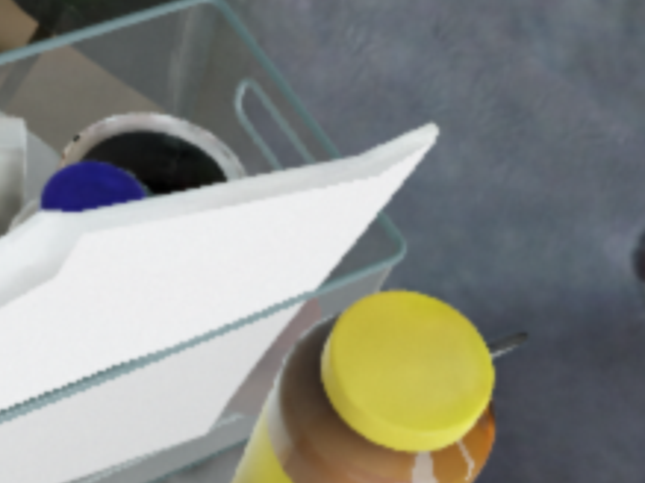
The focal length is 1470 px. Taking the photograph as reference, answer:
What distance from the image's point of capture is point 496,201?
1.09 metres

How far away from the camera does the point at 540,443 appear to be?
1.04m

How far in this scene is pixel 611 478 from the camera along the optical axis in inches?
40.12

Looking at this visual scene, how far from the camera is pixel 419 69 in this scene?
3.344 ft

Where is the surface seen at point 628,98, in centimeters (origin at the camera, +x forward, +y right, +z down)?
(104.9, 20.8, -9.7)

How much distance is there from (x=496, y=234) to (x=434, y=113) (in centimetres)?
10.9

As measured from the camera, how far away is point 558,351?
1085 millimetres

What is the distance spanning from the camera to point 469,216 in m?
1.09

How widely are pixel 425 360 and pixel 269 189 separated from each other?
3.47 inches

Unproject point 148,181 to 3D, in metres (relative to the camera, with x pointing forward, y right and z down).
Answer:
(0.686, -0.081, -0.028)

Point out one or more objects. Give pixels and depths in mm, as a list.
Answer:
- white tall package (86,293): 435 mm

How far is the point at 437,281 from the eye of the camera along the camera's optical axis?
1.09 metres

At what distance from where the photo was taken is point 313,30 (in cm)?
96.6

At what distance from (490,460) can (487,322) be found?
0.12m

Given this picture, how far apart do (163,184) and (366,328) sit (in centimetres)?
21.9
